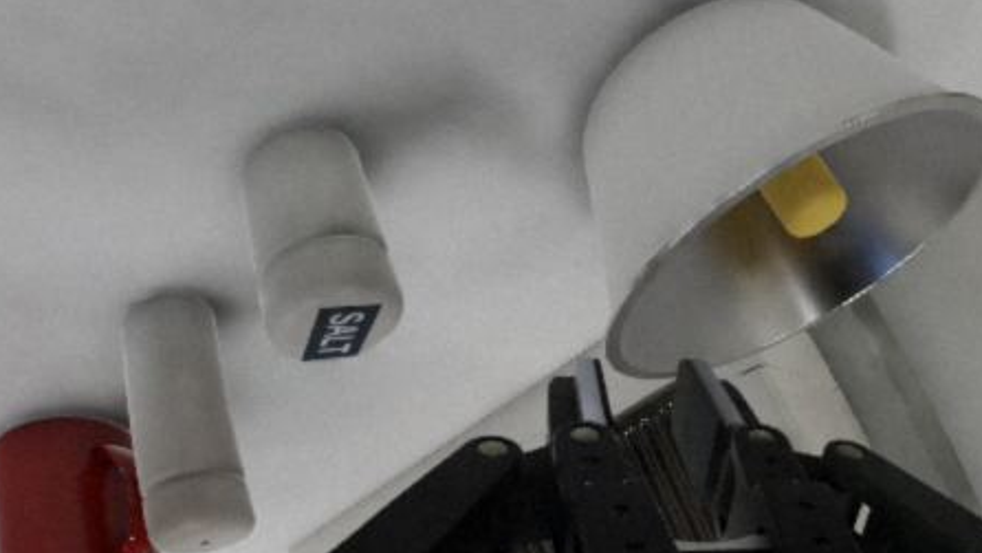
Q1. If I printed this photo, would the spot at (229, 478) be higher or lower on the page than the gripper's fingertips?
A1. Lower

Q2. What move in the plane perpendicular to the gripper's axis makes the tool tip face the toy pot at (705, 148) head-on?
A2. Right by 1.6 centimetres / up by 6.5 centimetres

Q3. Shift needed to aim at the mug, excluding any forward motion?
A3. Left by 21.5 centimetres / down by 6.5 centimetres

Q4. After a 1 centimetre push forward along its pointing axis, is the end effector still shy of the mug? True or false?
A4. True

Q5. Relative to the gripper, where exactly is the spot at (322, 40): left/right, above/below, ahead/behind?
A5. Left by 8.0 centimetres / up by 9.4 centimetres / forward by 1.5 centimetres

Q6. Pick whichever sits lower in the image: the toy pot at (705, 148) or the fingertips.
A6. The fingertips

